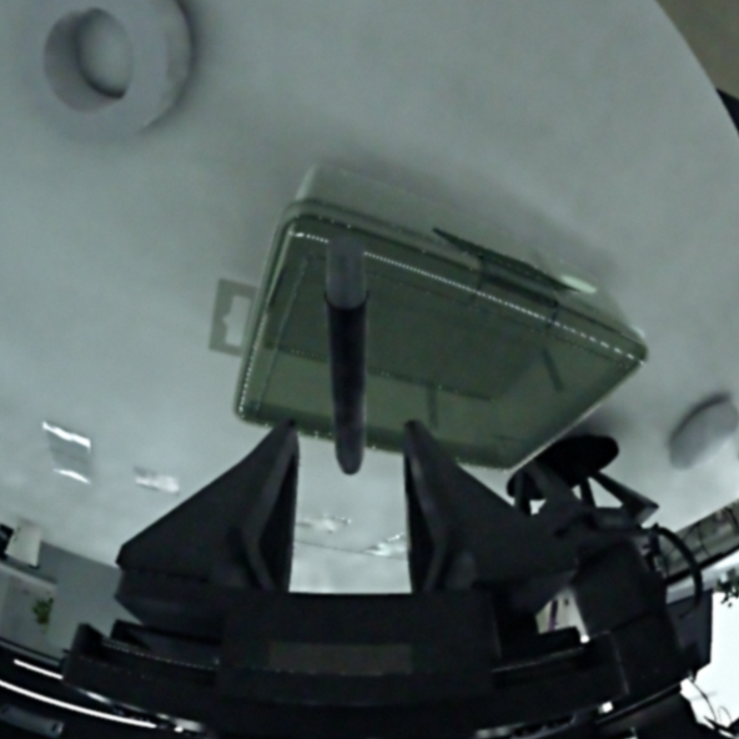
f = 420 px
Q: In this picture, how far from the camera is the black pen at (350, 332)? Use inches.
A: about 4.8 inches
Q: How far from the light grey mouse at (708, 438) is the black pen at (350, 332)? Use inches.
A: about 13.6 inches
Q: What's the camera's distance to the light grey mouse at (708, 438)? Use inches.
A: about 10.8 inches
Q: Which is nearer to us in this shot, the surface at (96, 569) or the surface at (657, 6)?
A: the surface at (657, 6)
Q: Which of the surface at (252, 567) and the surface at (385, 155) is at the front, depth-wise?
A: the surface at (252, 567)
